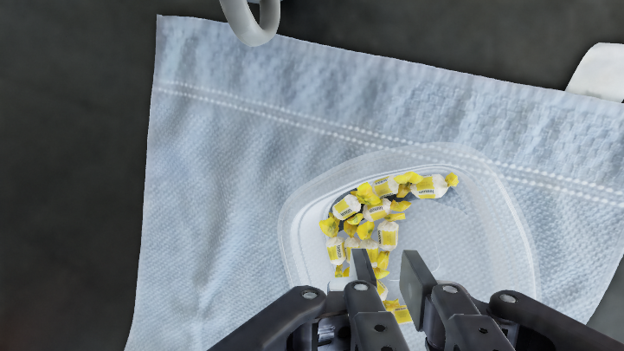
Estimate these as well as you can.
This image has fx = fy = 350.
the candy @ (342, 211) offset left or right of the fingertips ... 1.3 cm to the left
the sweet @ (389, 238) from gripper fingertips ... 11.4 cm
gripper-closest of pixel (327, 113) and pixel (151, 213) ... Pixel (327, 113)
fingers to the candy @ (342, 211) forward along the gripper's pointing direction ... 12.0 cm
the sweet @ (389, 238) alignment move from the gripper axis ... 2.6 cm to the right, 2.8 cm down
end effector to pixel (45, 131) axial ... 23.5 cm
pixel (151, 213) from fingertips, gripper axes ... 20.7 cm to the left, 3.1 cm down, 19.5 cm forward
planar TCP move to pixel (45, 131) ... 32.7 cm to the left, 5.0 cm up
